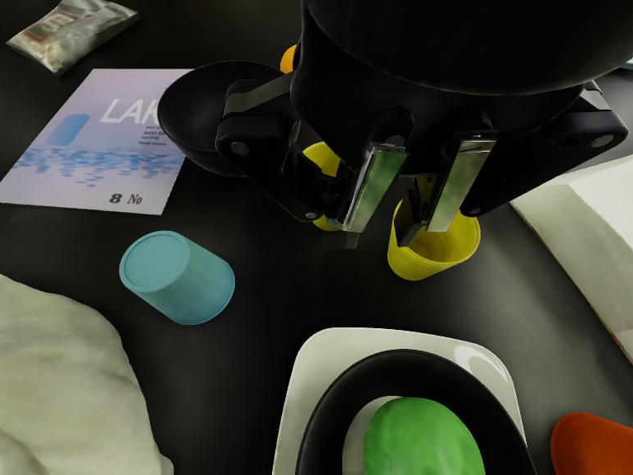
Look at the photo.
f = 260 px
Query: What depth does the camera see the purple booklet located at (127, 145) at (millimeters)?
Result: Estimated at 394 mm.
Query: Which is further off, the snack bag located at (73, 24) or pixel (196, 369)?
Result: I think the snack bag located at (73, 24).
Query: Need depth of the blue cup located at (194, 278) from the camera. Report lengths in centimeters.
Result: Approximately 22.8 cm.
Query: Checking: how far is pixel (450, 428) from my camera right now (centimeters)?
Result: It's 16.4 cm away.
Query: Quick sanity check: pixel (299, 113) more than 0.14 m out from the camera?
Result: No.
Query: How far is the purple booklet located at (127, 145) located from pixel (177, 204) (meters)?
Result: About 0.138 m apart.
